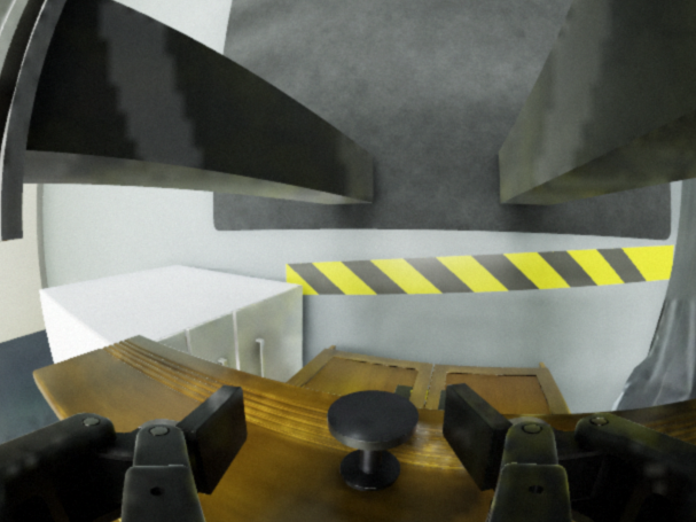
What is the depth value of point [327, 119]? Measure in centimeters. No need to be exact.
Depth: 83 cm.
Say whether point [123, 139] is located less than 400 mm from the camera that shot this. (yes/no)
Yes.
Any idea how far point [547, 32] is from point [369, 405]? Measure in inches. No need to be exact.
Somewhere around 40 in.
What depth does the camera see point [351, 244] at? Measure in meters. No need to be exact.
Approximately 0.86 m.
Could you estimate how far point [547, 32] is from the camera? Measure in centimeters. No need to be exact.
It's roughly 56 cm from the lens.
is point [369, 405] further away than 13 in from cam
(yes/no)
No.
